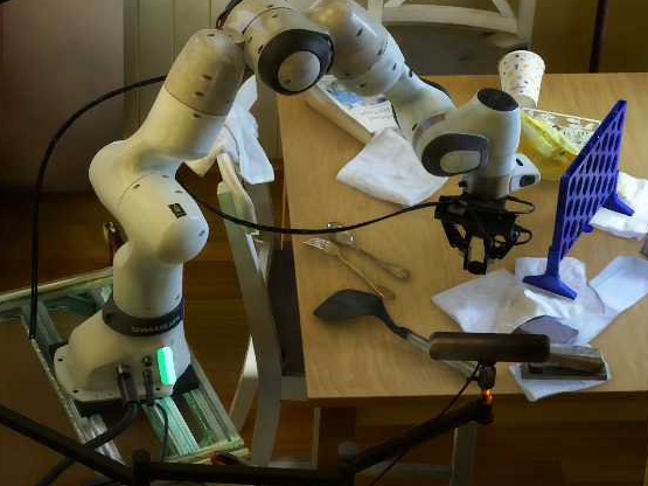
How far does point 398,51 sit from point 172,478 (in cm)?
80.1

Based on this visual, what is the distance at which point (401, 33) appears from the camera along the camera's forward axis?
5.24 metres

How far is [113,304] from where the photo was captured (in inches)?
153.81

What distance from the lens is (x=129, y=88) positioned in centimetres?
383.2

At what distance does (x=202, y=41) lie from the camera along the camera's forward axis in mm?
3669

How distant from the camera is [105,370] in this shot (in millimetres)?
3917

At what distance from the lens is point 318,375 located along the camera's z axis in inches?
159.67

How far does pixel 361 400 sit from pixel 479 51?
1.37 meters

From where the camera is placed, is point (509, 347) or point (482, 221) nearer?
point (509, 347)

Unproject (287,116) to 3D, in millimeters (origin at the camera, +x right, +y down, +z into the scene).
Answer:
(-69, -241, 4609)

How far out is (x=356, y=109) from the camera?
4569 mm

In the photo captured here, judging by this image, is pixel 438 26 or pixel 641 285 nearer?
pixel 641 285

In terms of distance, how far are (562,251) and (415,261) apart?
0.26 metres

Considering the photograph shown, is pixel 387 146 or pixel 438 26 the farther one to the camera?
pixel 438 26

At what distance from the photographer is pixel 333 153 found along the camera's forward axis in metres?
4.53

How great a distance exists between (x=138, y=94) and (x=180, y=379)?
1.65 metres

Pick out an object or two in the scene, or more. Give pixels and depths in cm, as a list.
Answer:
- white napkin (515, 298): 420.5 cm
- white strip (618, 290): 425.3 cm

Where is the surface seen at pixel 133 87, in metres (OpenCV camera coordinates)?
(-0.300, -0.246, 3.829)
